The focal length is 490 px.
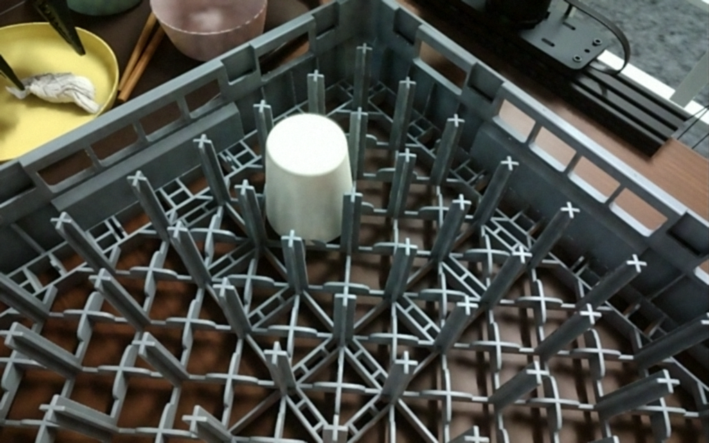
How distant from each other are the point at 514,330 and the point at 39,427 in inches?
13.58

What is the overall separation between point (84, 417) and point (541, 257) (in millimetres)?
326

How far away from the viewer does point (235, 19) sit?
0.56m

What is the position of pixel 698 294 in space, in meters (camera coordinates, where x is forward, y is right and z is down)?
(0.363, 0.255, 0.054)

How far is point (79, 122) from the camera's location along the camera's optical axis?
468mm

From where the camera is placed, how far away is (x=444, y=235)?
0.37 m

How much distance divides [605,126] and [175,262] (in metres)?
0.44

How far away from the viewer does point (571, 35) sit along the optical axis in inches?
20.35

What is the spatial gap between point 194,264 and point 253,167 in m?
0.12

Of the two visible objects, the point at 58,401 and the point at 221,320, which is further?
the point at 221,320

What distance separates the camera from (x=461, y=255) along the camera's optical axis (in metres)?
0.40

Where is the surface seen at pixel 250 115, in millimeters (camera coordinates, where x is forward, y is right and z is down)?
(461, -98, -100)

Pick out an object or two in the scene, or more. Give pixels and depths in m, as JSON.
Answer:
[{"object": "crumpled white tissue", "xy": [61, 91], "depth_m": 0.465}, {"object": "grey dishwasher rack", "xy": [338, 48], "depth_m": 0.478}, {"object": "white cup", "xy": [295, 197], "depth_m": 0.352}]

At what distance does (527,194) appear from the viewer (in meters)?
0.42

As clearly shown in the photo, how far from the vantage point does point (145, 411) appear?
0.35 metres

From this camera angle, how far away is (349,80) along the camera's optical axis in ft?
1.66

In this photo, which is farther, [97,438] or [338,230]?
[338,230]

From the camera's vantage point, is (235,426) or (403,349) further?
(403,349)
